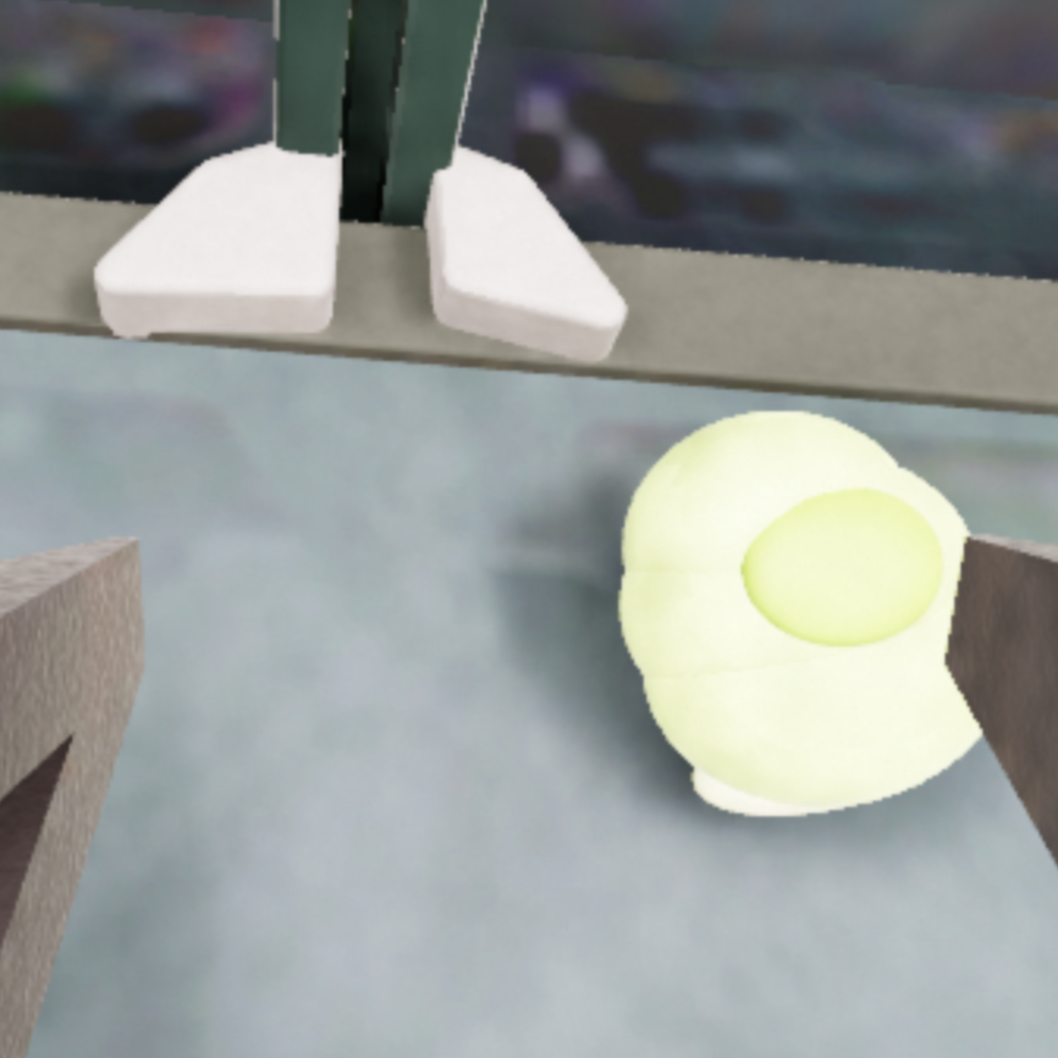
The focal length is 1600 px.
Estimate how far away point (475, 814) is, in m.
0.20
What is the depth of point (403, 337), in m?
0.23
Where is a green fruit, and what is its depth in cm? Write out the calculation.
Location: (836, 692)
Edge pixels: (785, 411), (810, 812)
Size in the image = sqrt((810 - 785)^2 + (812 - 411)^2) = 402 px
Real size: about 4.7 cm
Depth = focal length * real size / size in the image = 1600 * 4.7 / 402 = 18.7 cm
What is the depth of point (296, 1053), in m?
0.19
